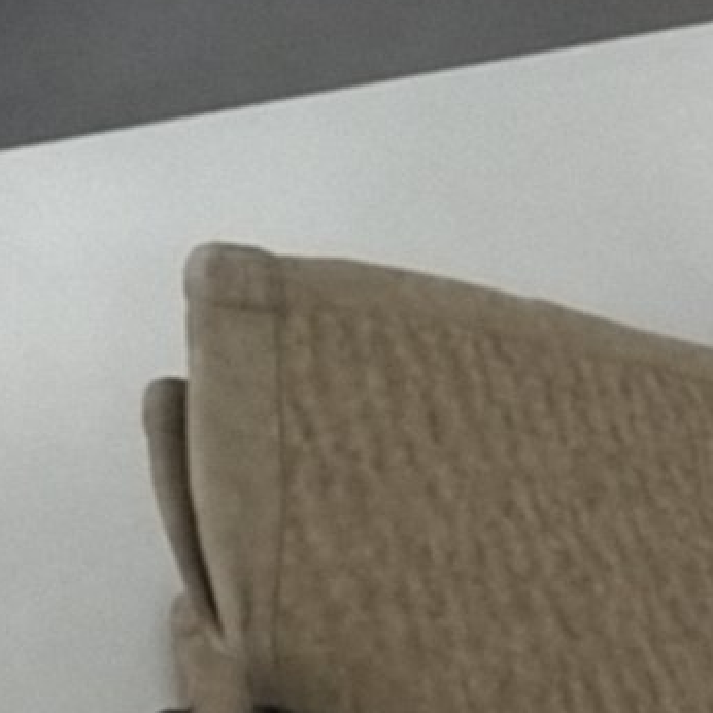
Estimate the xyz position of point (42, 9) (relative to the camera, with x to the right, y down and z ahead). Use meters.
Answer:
(-0.510, -0.563, 1.654)

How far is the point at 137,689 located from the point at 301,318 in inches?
7.18

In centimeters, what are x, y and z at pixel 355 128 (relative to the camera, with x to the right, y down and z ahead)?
(-0.1, -8.5, 39.0)

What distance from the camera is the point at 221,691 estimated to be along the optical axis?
14.5cm

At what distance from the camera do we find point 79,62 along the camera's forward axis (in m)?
1.581

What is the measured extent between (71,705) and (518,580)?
0.636 feet

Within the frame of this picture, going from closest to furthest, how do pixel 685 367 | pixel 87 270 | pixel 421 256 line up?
1. pixel 685 367
2. pixel 421 256
3. pixel 87 270

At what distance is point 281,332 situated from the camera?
191mm

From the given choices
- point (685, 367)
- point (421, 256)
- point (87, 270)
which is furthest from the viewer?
point (87, 270)

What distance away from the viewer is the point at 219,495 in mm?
169

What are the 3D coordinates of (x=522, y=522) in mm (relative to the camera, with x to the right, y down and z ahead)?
(32, 32, 204)

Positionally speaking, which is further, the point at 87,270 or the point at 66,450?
the point at 87,270

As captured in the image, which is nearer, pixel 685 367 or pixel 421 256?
pixel 685 367

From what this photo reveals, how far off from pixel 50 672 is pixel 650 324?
222mm

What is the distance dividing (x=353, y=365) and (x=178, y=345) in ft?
0.610

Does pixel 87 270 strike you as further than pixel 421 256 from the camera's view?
Yes

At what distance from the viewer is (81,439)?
367 millimetres

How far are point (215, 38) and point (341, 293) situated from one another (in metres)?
1.413

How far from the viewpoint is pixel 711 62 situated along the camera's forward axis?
1.194 feet

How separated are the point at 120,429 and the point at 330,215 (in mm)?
108

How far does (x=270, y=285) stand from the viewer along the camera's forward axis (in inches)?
7.59

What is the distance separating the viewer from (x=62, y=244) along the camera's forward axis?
1.325ft

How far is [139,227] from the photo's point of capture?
0.398 meters
